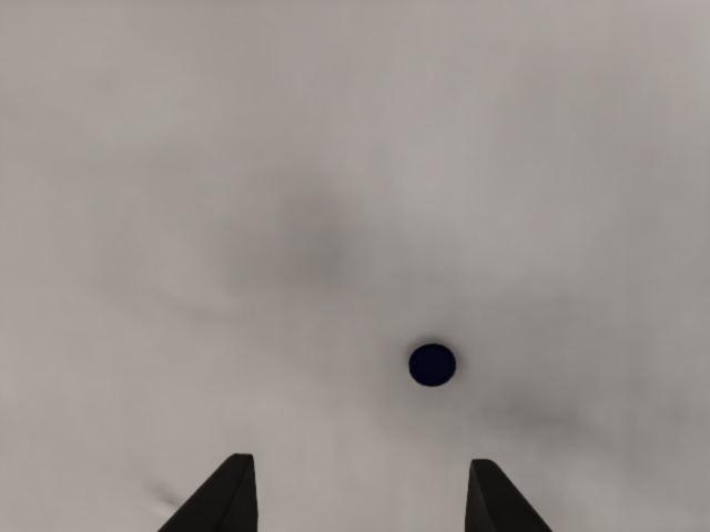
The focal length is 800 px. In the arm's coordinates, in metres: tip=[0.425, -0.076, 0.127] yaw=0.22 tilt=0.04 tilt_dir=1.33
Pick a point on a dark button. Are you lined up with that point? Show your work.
Dark button: at (437, 357)
Going straight down, the gripper lands at: (361, 329)
Offset right in the image ≈ 0.014 m
Offset up in the image ≈ -0.005 m
Image right, in the arm's axes = (cos(yaw), sin(yaw)) = (cos(0.22), sin(0.22)) = (0.976, 0.218)
Image up, in the arm's axes = (-sin(yaw), cos(yaw)) = (-0.218, 0.976)
Move = offset right × image right + offset up × image up = 0.014 × (0.976, 0.218) + (-0.005) × (-0.218, 0.976) = (0.015, -0.002) m
New position = tip + move = (0.425, -0.076) + (0.015, -0.002) = (0.440, -0.078) m
Length of the move = √(0.015² + (-0.002)²) = 0.015 m
Lined up (within 0.02 m)? 0.015 < 0.02, so yes
